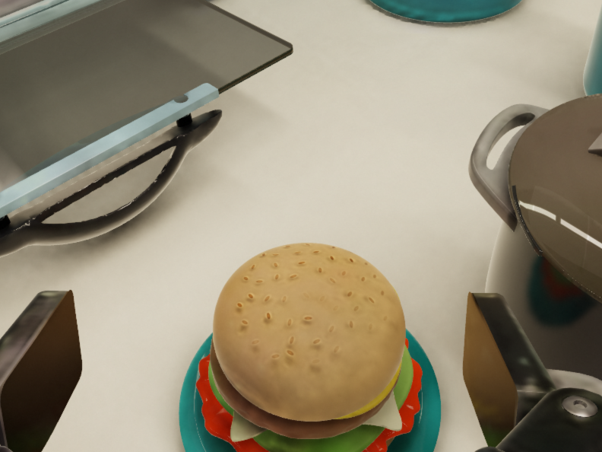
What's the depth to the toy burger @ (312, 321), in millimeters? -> 211 mm
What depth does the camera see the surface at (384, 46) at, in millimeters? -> 442 mm
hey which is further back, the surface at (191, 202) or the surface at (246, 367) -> The surface at (191, 202)
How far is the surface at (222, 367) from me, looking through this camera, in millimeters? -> 220 mm
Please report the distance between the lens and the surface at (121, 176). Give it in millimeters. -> 365 mm
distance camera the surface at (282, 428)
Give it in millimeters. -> 218 mm
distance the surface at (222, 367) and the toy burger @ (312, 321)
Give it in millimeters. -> 34 mm
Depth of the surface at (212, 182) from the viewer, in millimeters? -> 359 mm
